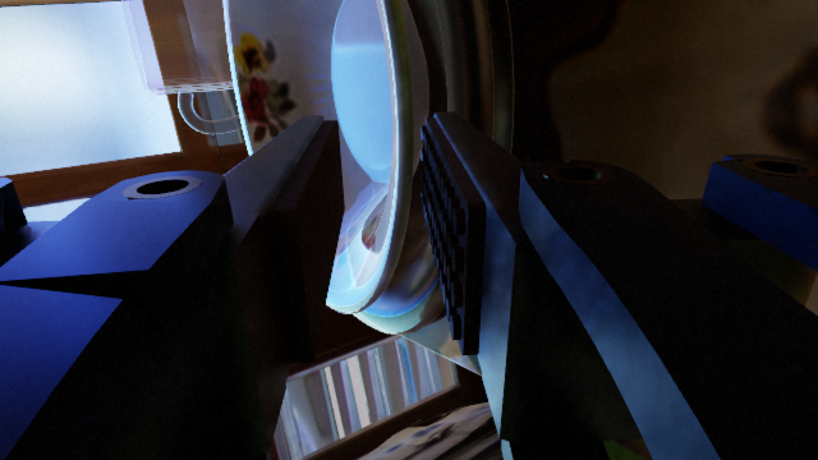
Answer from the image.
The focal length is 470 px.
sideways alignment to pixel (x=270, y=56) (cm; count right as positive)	-5.9
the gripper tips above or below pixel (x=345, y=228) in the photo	above
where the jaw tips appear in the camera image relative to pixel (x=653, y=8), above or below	below
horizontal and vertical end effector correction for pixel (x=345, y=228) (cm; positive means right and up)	[-1.8, -6.0]
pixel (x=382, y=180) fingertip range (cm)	12.1
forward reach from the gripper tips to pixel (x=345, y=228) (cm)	10.8
